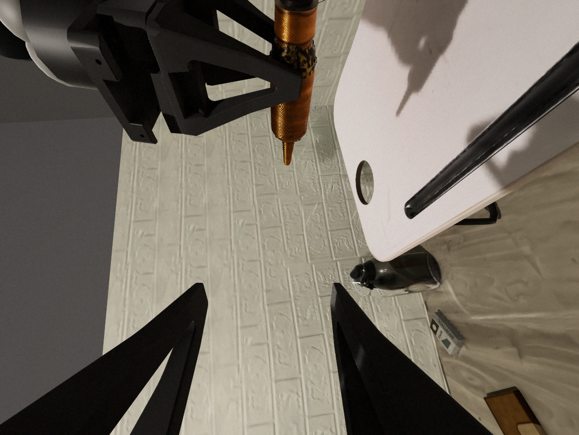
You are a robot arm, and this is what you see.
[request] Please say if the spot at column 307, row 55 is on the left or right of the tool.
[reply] Right
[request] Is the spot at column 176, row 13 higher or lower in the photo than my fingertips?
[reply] Higher
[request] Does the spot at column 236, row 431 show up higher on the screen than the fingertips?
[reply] No
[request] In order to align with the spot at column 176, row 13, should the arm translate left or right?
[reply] Left
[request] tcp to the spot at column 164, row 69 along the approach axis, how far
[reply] ~7.2 centimetres
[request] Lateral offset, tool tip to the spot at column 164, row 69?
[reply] Left 5.4 centimetres
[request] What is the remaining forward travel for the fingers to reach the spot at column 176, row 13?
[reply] ~7.7 centimetres
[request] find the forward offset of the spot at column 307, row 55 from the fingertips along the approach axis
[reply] ~9.4 centimetres
